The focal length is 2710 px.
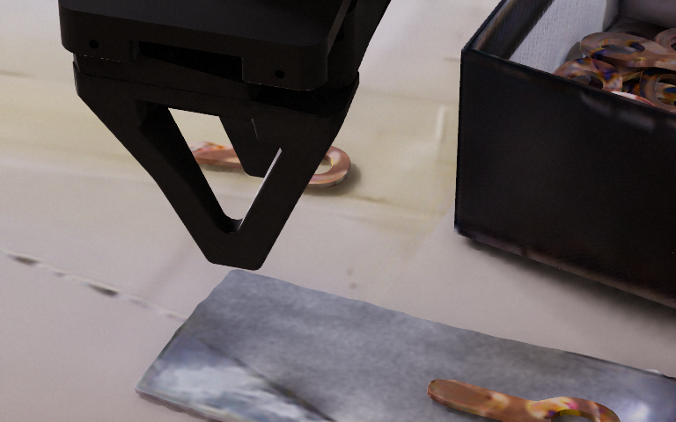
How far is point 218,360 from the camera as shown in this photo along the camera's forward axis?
75.0cm

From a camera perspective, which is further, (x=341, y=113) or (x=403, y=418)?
(x=403, y=418)

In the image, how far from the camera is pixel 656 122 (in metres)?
0.731

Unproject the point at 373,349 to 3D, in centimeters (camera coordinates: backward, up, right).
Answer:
(-75.4, -3.9, 1.0)

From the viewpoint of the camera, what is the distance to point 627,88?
0.828 metres

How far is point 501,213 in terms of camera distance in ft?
2.555

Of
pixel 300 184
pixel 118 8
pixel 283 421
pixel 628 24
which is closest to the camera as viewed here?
pixel 118 8

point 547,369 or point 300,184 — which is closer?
point 300,184

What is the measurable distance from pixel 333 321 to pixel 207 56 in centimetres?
13.4

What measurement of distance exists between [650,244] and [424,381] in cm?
7.5

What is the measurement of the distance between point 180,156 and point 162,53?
41 mm

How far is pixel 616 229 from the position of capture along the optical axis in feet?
2.498

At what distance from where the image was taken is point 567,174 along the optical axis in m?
0.758

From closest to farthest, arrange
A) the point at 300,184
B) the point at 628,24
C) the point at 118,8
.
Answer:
the point at 118,8 → the point at 300,184 → the point at 628,24

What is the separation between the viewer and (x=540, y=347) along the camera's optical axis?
0.754m

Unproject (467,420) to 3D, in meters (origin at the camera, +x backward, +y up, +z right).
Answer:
(-0.733, -0.057, 0.035)

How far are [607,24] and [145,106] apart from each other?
243 millimetres

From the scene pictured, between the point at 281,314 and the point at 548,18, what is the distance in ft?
0.407

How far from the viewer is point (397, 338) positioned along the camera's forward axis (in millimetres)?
757

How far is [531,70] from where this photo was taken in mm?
742

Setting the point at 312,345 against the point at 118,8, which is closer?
the point at 118,8

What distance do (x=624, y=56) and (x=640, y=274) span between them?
86 mm

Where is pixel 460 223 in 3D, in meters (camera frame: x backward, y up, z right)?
(-0.789, -0.004, 0.036)
